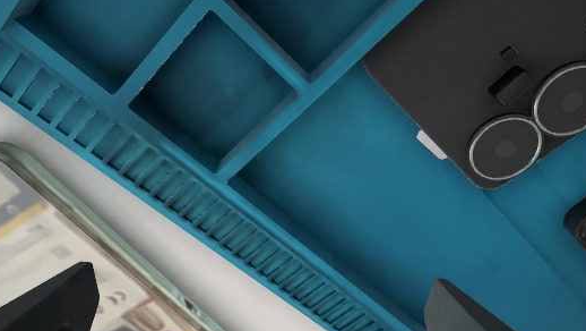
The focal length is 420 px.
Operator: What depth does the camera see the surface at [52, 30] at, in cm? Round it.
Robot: 12 cm
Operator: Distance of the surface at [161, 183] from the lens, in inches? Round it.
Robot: 6 in
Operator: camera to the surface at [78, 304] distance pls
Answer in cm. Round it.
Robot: 10 cm
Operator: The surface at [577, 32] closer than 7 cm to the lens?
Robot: no
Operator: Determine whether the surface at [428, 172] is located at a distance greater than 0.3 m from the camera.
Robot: no
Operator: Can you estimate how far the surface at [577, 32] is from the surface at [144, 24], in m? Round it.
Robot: 0.13 m
